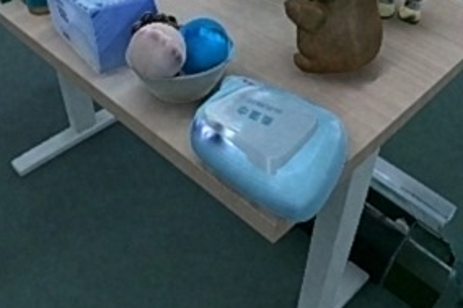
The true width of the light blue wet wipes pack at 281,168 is 148 millimeters.
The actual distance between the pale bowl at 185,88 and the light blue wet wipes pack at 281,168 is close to 159 millimeters.
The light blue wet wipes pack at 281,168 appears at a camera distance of 406 millimeters.
